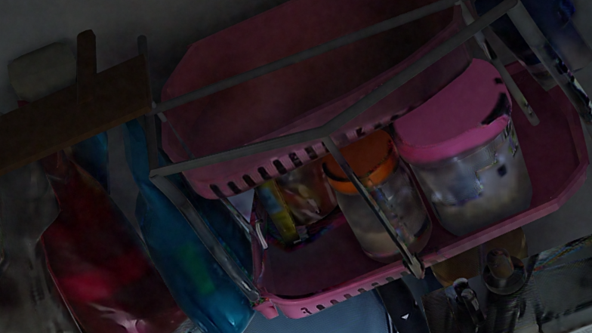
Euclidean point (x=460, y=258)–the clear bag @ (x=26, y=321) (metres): 0.53
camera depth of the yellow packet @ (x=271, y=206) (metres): 1.29
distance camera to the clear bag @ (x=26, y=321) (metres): 1.32
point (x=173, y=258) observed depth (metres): 1.22
